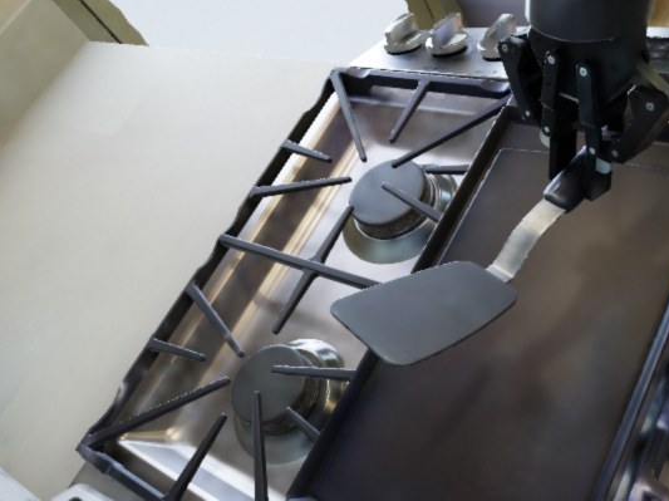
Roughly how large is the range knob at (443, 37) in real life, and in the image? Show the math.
Actual size ≈ 4.8 cm
Opposite edges: (425, 44), (463, 30)
Size in pixels = √((463 - 425)² + (44 - 30)²) = 40 px
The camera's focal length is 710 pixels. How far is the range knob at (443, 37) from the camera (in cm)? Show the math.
Depth = focal length × actual size / size in pixels = 710 × 4.8 / 40 = 85.2 cm
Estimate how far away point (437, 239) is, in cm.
61.6
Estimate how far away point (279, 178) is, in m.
0.834
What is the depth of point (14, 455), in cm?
78.1
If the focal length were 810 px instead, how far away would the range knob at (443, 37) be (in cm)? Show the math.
Depth = focal length × actual size / size in pixels = 810 × 4.8 / 40 = 97.2 cm
